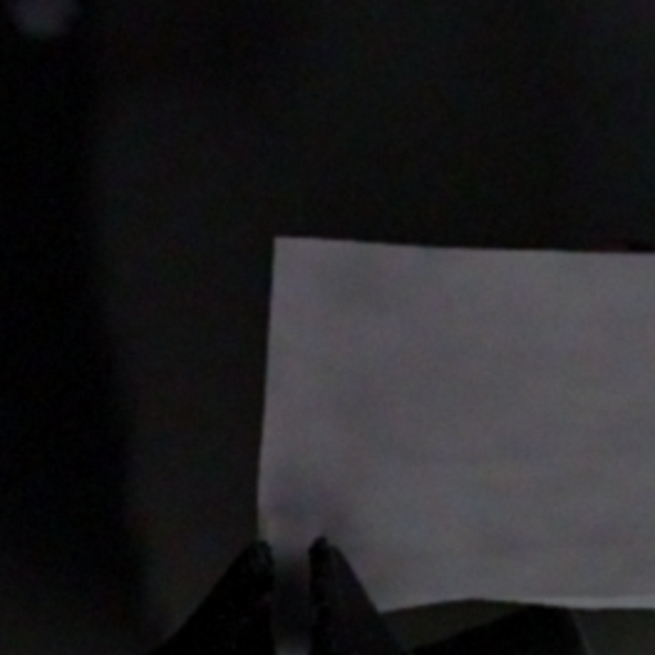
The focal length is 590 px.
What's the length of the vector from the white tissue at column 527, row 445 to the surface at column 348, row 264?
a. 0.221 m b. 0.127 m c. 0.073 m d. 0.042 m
d.
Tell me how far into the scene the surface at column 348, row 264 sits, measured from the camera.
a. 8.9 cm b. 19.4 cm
a.
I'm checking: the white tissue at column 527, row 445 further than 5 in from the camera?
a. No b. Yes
a.
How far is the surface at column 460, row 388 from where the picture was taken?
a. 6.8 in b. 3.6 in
b.
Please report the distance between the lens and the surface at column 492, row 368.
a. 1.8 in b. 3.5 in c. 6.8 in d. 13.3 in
b.
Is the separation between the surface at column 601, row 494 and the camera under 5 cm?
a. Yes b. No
b.
